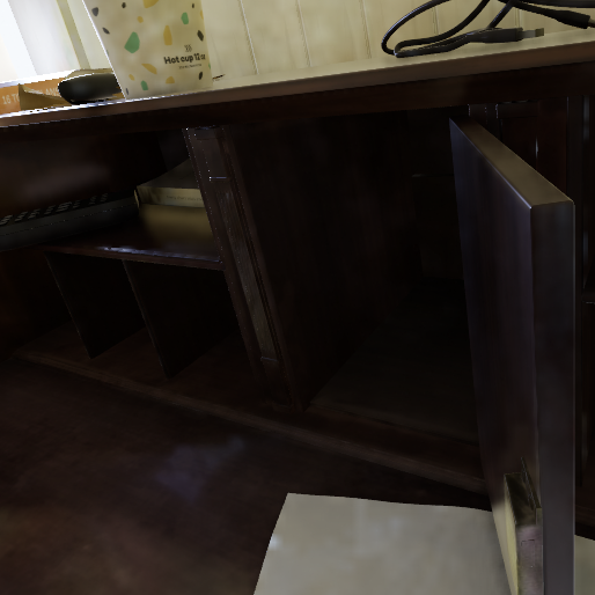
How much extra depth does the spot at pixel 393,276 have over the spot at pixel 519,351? Approx. 380mm
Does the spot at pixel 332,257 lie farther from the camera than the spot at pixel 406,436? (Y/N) Y
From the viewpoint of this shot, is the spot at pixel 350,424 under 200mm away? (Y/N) N
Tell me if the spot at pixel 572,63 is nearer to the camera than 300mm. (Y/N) Y
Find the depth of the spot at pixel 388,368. Approx. 433mm
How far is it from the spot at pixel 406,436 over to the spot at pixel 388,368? Approx. 81mm
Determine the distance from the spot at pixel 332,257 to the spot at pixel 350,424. Approx. 135mm
